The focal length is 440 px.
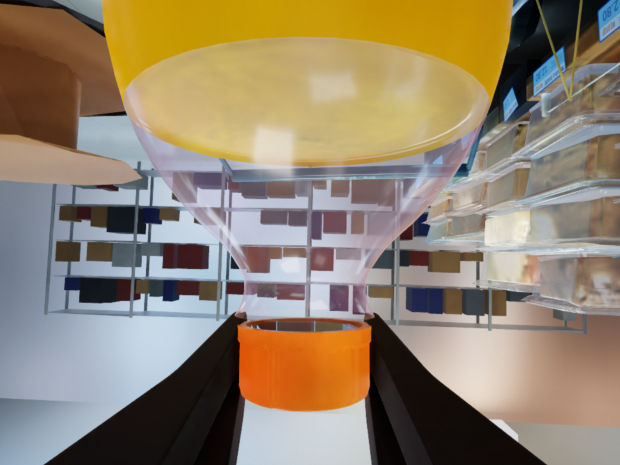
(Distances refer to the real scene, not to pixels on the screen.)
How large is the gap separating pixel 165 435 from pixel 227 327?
1.58 inches

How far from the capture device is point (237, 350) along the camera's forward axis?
0.328 feet

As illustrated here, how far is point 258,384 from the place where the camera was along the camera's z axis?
93 millimetres

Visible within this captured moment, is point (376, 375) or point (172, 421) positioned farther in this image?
point (376, 375)

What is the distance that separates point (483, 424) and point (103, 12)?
0.341 ft

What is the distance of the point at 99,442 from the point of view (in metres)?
0.060

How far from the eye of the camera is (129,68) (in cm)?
8.3

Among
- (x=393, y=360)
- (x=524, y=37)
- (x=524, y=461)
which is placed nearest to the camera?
(x=524, y=461)

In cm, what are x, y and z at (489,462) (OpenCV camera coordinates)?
(2.3, 2.9, 5.7)

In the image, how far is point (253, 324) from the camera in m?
0.111

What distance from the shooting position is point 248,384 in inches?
3.76

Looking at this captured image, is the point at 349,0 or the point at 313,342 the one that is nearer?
the point at 349,0

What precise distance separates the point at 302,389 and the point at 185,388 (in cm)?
2.5

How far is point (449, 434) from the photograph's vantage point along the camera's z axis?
62mm

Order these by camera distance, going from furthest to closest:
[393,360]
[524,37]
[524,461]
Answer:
[524,37], [393,360], [524,461]

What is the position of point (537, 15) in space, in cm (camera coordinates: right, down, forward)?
(35.0, -33.5, 68.8)

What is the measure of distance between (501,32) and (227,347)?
8.2 cm

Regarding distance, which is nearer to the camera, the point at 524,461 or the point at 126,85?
the point at 524,461

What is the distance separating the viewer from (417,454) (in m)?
0.064

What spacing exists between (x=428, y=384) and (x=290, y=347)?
2.8cm

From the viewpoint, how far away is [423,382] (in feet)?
0.252

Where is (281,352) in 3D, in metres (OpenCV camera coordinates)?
(-0.006, 0.025, 0.091)
